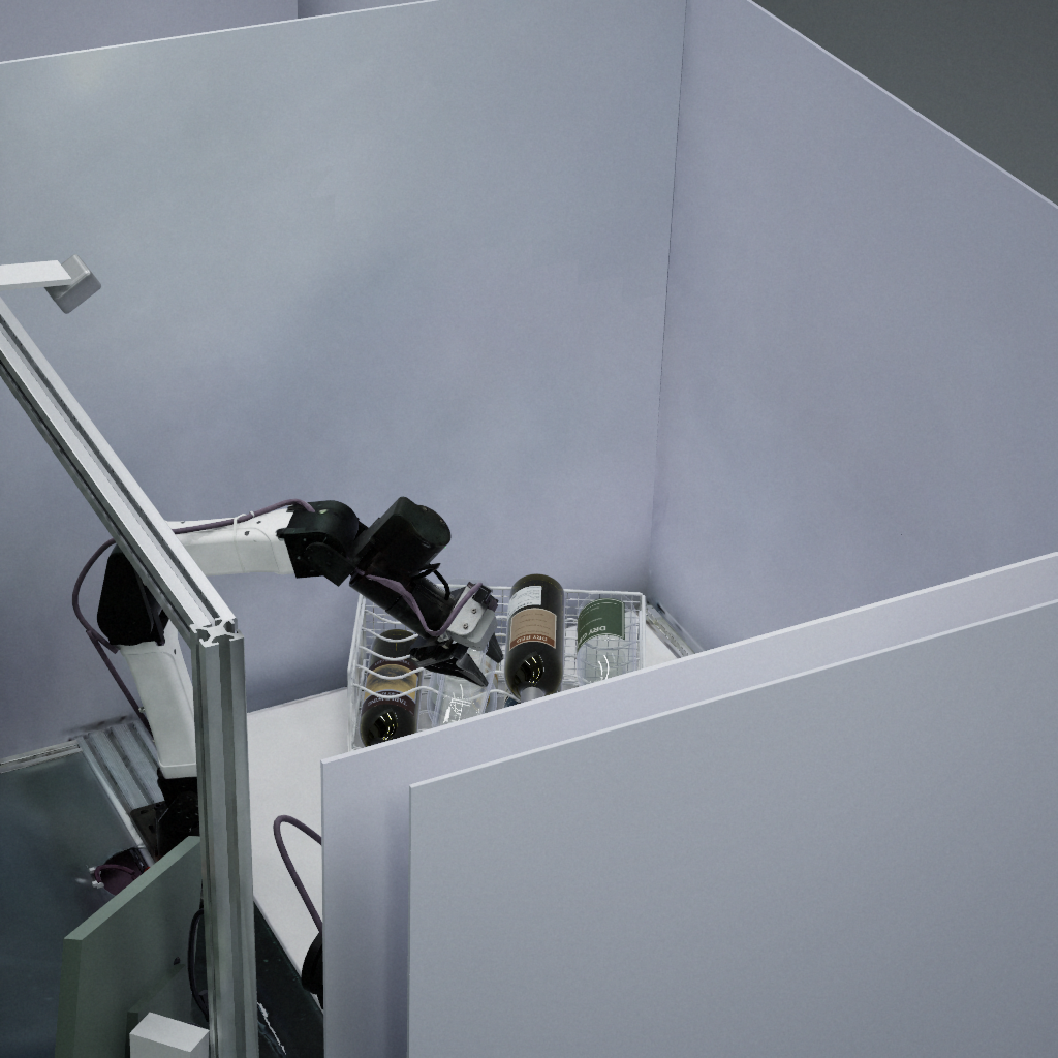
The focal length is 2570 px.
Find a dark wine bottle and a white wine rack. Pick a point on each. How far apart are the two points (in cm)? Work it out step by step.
Dark wine bottle: pixel (537, 595), depth ~ 329.1 cm
White wine rack: pixel (358, 665), depth ~ 324.9 cm
Difference in the image plane ~ 24.4 cm
Depth difference = 329.1 - 324.9 = 4.2 cm
Total distance = sqrt(difference in the image plane**2 + depth difference**2) = sqrt(24.4**2 + 4.2**2) = 24.8 cm
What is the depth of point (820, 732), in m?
2.00
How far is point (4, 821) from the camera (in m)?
3.16
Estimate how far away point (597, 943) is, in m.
2.00
